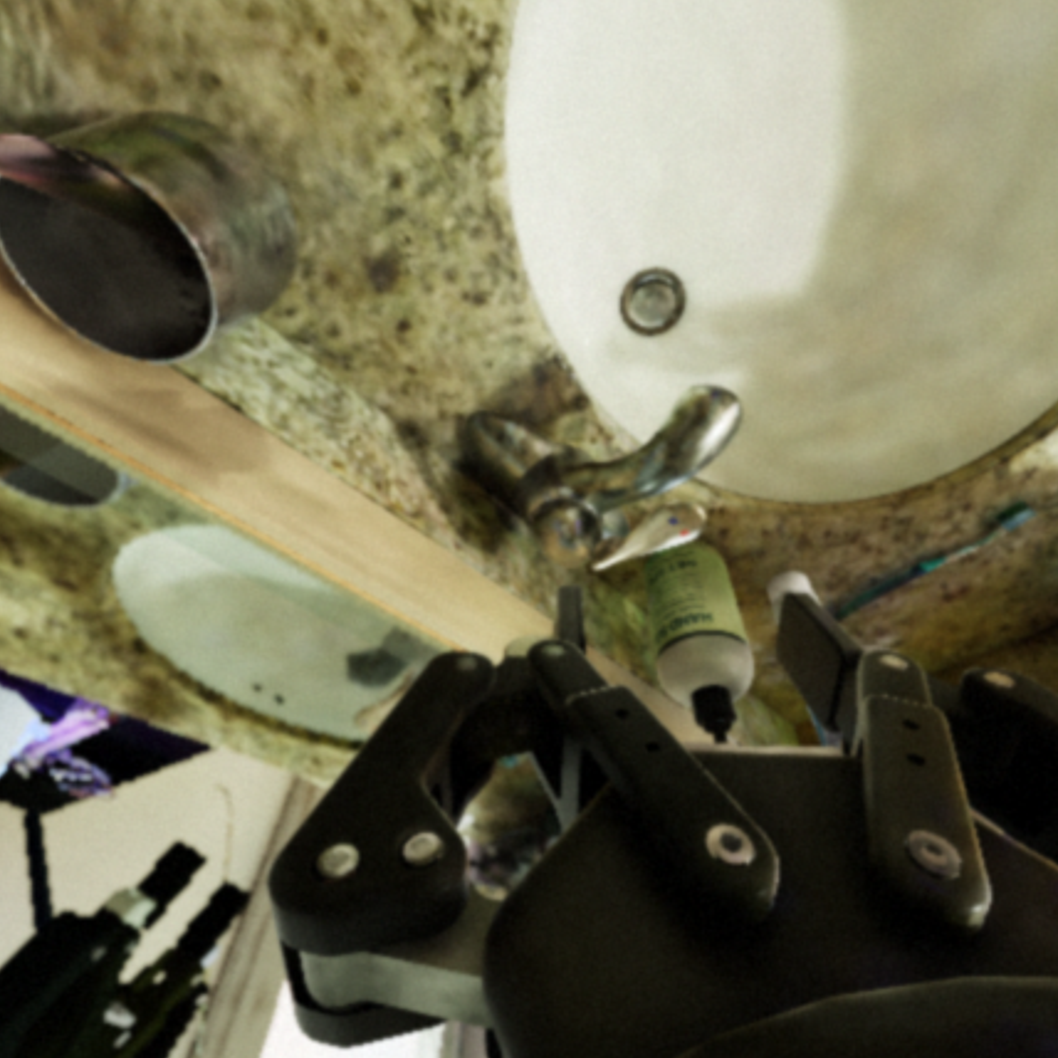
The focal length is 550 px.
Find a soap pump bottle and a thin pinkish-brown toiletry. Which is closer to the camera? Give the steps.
Soap pump bottle: pixel (685, 574), depth ~ 41.5 cm
Thin pinkish-brown toiletry: pixel (50, 179), depth ~ 18.9 cm
Comparison: 18.9 < 41.5
Closer: thin pinkish-brown toiletry
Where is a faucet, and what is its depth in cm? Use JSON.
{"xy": [681, 448], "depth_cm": 30.1}
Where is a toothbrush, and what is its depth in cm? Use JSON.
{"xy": [1014, 520], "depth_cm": 41.8}
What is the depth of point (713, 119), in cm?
38.5
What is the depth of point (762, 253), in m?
0.44
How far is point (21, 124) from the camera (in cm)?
27.4
